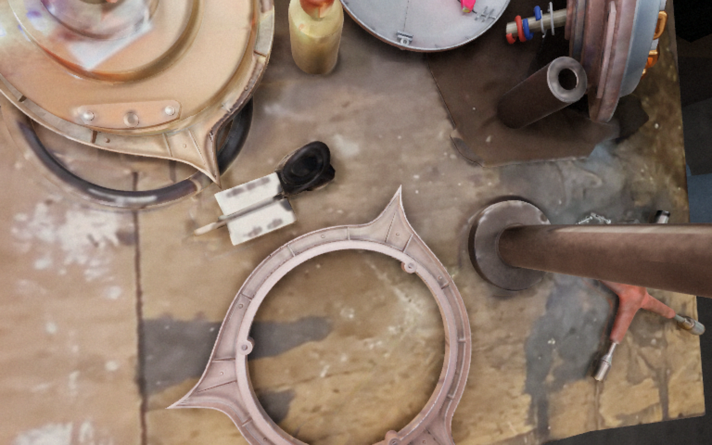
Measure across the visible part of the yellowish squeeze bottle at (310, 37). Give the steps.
Real size ≈ 4.3 cm
Edges: (290, 37), (340, 37)
Size in the image = 340 - 290 = 50 px
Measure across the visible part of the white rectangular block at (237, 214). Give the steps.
Real size ≈ 8.2 cm
Edges: (192, 232), (283, 197)
Size in the image = √((283 - 192)² + (232 - 197)²) = 97 px
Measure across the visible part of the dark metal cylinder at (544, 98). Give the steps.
Real size ≈ 4.0 cm
Edges: (530, 76), (554, 112)
Size in the image = √((554 - 530)² + (112 - 76)²) = 43 px
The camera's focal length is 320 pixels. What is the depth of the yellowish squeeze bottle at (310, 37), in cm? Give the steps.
Depth = focal length × real size / size in the image = 320 × 4.3 / 50 = 27.5 cm
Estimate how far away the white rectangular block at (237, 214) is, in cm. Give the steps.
Depth = focal length × real size / size in the image = 320 × 8.2 / 97 = 27.1 cm
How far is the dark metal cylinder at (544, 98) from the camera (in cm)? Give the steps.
Depth = focal length × real size / size in the image = 320 × 4.0 / 43 = 29.8 cm
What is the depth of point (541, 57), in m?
0.377
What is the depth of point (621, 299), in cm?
35.8
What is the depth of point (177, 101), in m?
0.256
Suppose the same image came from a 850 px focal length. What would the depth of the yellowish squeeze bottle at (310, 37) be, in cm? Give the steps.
Depth = focal length × real size / size in the image = 850 × 4.3 / 50 = 73.1 cm
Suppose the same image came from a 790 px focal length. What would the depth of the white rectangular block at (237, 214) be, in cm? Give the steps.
Depth = focal length × real size / size in the image = 790 × 8.2 / 97 = 66.8 cm
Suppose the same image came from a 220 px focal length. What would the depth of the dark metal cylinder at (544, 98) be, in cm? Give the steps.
Depth = focal length × real size / size in the image = 220 × 4.0 / 43 = 20.5 cm
